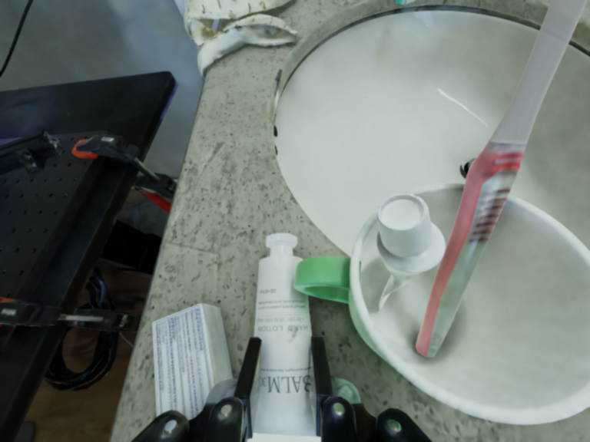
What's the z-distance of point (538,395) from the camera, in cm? 6.5 centimetres
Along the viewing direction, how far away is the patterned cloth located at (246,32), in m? 0.309 metres
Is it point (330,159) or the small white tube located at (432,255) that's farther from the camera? Point (330,159)
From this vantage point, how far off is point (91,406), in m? 0.935 metres
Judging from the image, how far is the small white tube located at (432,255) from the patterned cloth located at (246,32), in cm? 37.1 centimetres
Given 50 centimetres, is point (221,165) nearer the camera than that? Yes
